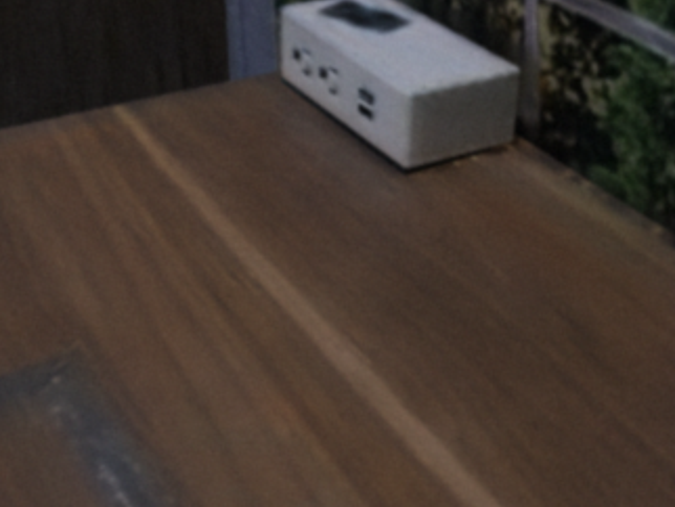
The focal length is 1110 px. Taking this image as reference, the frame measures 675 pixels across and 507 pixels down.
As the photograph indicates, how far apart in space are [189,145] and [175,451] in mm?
236

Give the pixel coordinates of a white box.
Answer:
(384,45)

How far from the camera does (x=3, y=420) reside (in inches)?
16.32

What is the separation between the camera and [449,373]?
433mm

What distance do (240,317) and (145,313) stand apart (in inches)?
1.55

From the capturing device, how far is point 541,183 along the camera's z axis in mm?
561

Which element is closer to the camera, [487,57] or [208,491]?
[208,491]

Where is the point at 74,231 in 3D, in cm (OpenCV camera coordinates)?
(-12.1, -1.0, 52.4)

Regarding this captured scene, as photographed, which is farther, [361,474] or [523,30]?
[523,30]

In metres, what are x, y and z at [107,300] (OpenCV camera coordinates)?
(-0.096, 0.020, 0.477)

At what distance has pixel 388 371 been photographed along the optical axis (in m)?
0.435

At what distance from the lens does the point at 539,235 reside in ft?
1.702

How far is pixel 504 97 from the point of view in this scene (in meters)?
0.575

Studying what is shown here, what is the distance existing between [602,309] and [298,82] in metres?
0.252

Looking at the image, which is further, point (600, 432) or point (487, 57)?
point (487, 57)

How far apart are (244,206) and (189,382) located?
0.438 ft

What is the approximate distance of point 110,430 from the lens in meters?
0.409

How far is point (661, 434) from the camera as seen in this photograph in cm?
40.2
